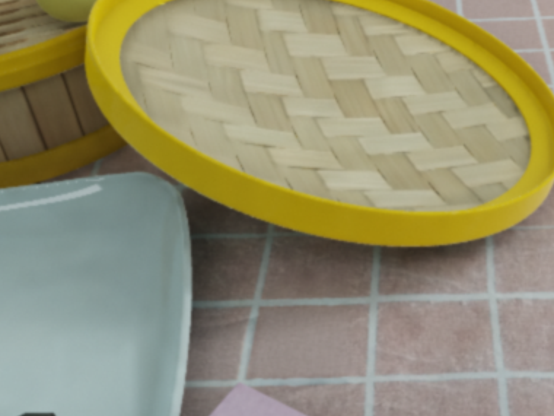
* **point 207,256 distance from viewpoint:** 0.364 m
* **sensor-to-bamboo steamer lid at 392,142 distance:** 0.381 m
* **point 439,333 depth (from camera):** 0.311 m
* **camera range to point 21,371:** 0.318 m
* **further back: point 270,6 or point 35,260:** point 270,6
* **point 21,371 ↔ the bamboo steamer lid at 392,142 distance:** 0.186 m
